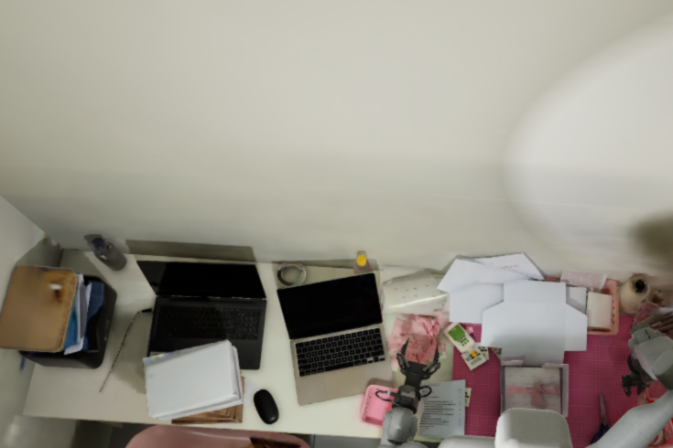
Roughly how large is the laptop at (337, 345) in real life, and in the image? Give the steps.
Actual span: about 38.6 cm
Opposite edges: (325, 279), (346, 396)
Span in the image = sqrt((346 - 325)^2 + (396 - 279)^2) = 119 px
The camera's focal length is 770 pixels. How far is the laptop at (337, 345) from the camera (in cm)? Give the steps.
Distance = focal length * actual span / span in the image = 770 * 38.6 / 119 = 249.8 cm
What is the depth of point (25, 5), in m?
1.391
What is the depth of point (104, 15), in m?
1.402
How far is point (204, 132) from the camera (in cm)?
179.3
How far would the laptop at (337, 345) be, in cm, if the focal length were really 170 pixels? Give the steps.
Distance = focal length * actual span / span in the image = 170 * 38.6 / 119 = 55.1 cm
